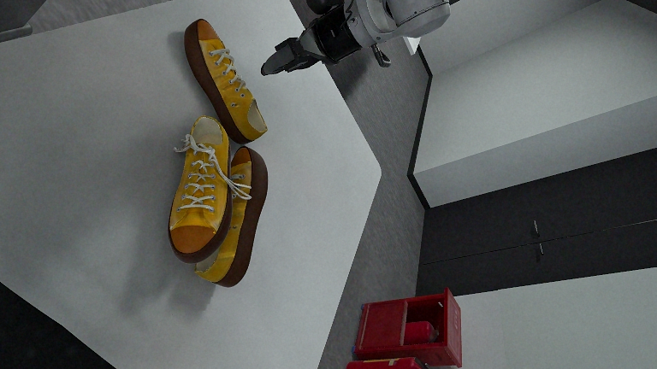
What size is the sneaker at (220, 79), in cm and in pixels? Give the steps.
Actual size ≈ 23.0 cm
Edges: (191, 24), (252, 140)
Apparent size = √((252 - 191)² + (140 - 24)²) = 131 px
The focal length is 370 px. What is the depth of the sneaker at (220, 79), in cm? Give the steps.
Depth = focal length · actual size / apparent size = 370 · 23.0 / 131 = 65.0 cm
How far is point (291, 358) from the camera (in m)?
0.681
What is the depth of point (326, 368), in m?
1.939
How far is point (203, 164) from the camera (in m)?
0.540
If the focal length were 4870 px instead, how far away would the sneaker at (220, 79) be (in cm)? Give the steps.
Depth = focal length · actual size / apparent size = 4870 · 23.0 / 131 = 855.0 cm
